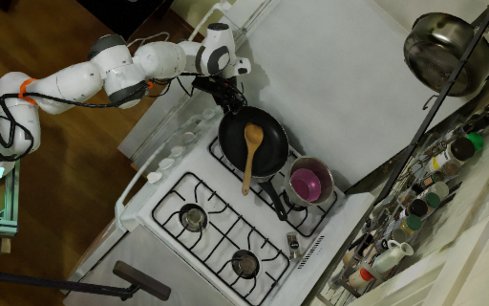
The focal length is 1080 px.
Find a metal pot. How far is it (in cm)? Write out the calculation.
Location: (308, 163)
Opposite edges: (284, 180), (334, 180)
Size in pixels = 334 − 284 = 50 px
Real size ≈ 17.7 cm
Depth = focal length × real size ÷ size in pixels = 1080 × 17.7 ÷ 50 = 382.3 cm
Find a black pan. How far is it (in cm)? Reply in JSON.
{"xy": [235, 146], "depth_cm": 365.3}
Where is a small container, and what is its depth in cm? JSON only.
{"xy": [435, 176], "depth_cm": 292.7}
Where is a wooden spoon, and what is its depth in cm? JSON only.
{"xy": [251, 133], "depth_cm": 369.6}
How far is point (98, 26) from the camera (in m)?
4.788
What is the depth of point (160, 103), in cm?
411.8
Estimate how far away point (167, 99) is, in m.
4.079
